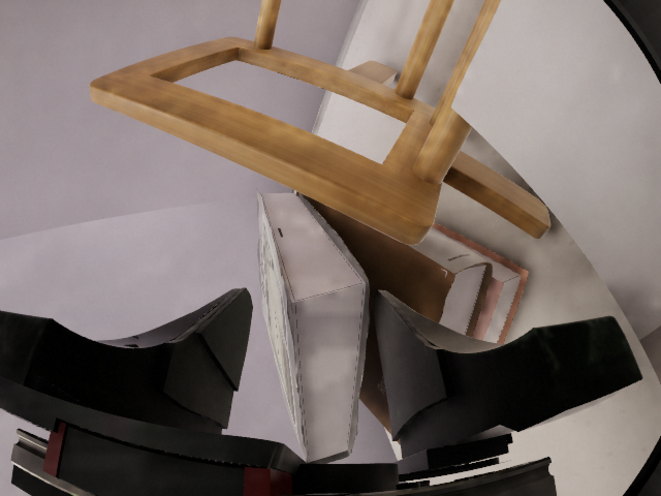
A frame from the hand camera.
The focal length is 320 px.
- real distance the wooden rack at (371, 199) to the spot at pixel (598, 225): 8 cm
- the spot at pixel (304, 163) depth from viewpoint: 12 cm
- far object the spot at pixel (169, 79) vs the wooden rack at (371, 199): The spot at pixel (169, 79)
- the spot at pixel (211, 42) z-depth: 21 cm
- sensor-to-spot at pixel (598, 225) distance: 6 cm
- the grey book at (324, 334) distance to camera: 15 cm
- distance from camera to the spot at pixel (460, 269): 15 cm
- distance from the spot at pixel (423, 220) to the grey book at (324, 334): 7 cm
